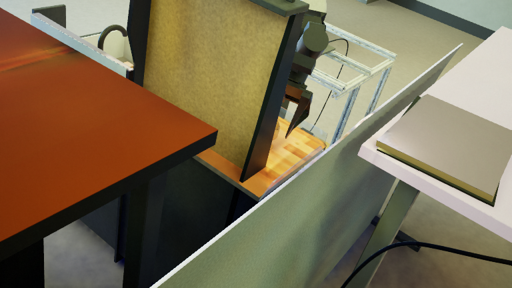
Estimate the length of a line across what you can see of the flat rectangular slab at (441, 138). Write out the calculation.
Actual size ≈ 20.8 cm
Edges: (400, 118), (504, 169)
Apparent size = √((504 − 400)² + (169 − 118)²) = 116 px
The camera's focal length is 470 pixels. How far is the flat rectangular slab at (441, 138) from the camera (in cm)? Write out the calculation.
Depth = focal length × actual size ÷ apparent size = 470 × 20.8 ÷ 116 = 84.3 cm
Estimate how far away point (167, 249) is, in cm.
118.9
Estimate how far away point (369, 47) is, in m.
1.608
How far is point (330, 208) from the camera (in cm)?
115.0
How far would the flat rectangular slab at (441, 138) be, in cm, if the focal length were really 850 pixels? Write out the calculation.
Depth = focal length × actual size ÷ apparent size = 850 × 20.8 ÷ 116 = 152.4 cm
